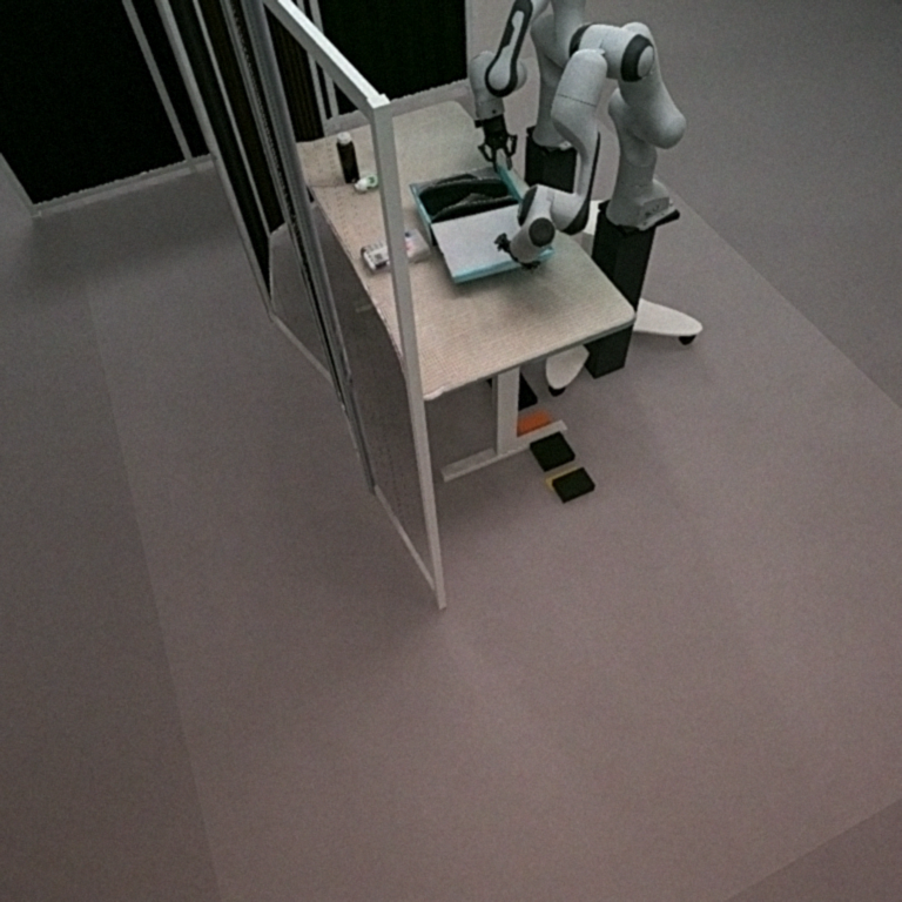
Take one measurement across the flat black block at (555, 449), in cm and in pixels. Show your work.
Actual span: about 13.3 cm
Edges: (535, 458), (568, 444)
Apparent span = sqrt((568 - 535)^2 + (458 - 444)^2) = 36 px
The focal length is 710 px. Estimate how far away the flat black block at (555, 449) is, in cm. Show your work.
Depth = focal length * actual span / apparent span = 710 * 13.3 / 36 = 262.3 cm
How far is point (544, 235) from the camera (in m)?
1.803
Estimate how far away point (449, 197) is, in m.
2.319
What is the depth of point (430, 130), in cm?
266.5
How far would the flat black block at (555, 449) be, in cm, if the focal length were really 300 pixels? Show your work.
Depth = focal length * actual span / apparent span = 300 * 13.3 / 36 = 110.8 cm
